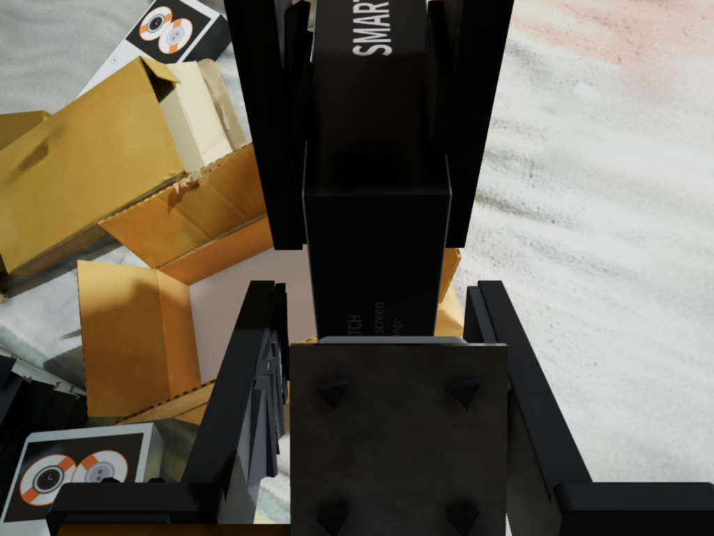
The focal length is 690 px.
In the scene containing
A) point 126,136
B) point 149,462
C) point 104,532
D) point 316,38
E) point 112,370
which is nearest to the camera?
point 104,532

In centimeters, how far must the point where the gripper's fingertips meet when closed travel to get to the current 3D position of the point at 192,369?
34.8

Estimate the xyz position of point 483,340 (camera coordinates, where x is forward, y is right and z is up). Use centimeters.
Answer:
(16.1, 3.0, -1.7)

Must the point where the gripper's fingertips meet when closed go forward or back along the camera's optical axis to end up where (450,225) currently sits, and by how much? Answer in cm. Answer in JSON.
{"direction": "back", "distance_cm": 3.8}

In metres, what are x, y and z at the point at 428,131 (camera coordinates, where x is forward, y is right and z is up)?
(0.143, 0.015, 0.028)

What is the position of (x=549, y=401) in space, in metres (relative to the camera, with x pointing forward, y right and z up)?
(0.140, 0.039, -0.027)

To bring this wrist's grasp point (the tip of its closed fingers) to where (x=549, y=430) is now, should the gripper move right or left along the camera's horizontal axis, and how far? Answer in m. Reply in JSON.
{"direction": "right", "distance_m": 0.032}

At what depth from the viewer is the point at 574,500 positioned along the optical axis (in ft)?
0.362

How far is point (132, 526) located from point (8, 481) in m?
0.469

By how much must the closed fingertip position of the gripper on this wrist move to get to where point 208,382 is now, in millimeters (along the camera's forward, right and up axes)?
(202, -90, -49)

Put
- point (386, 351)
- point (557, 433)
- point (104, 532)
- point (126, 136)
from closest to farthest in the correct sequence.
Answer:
1. point (386, 351)
2. point (104, 532)
3. point (557, 433)
4. point (126, 136)

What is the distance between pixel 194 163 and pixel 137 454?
0.791 feet

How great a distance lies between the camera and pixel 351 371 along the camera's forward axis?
0.085 metres

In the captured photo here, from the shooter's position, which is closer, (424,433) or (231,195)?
(424,433)

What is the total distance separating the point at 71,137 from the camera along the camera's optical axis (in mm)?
588

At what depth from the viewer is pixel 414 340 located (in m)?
0.098

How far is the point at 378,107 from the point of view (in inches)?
5.85

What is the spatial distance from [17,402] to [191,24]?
1.207ft

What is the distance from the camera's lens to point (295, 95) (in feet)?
0.420

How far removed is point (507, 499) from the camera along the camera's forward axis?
0.149m

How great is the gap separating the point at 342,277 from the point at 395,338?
0.171ft

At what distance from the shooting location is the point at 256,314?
6.68 inches

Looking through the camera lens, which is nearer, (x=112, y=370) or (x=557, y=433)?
(x=557, y=433)

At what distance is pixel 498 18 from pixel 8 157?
605 millimetres

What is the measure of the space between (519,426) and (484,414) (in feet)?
0.189

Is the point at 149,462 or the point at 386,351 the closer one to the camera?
the point at 386,351

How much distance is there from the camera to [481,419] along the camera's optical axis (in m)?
0.085
